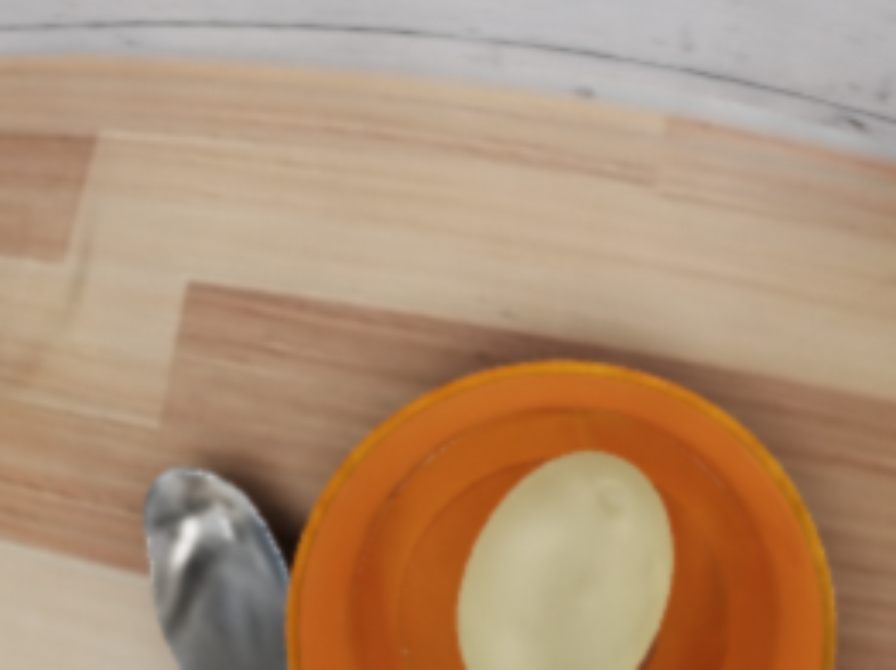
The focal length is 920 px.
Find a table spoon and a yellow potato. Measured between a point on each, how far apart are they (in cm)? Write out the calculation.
Table spoon: pixel (220, 637), depth: about 16.6 cm
Yellow potato: pixel (562, 569), depth: about 13.6 cm
Difference across the image: about 6.6 cm
Depth difference = 16.6 - 13.6 = 3.0 cm
Total distance = sqrt(difference across the image^2 + depth difference^2) = sqrt(6.6^2 + 3.0^2) = 7.2 cm
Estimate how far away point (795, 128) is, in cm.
17.0
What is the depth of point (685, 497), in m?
0.166
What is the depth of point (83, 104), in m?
0.176
